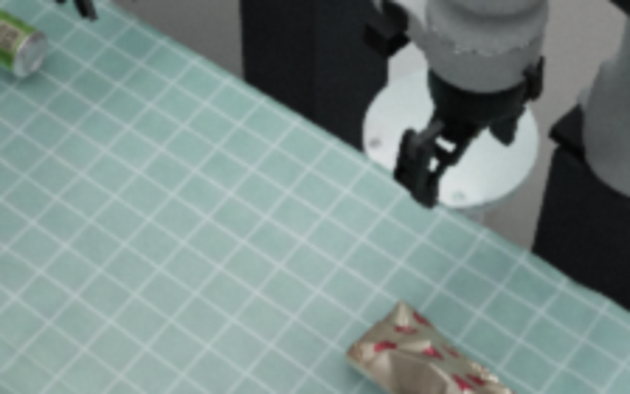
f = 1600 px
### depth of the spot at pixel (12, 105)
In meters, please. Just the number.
1.75

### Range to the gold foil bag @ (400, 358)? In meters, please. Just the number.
1.52

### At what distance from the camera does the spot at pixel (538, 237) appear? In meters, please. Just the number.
1.86

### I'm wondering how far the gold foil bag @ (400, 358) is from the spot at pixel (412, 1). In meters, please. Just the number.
0.45

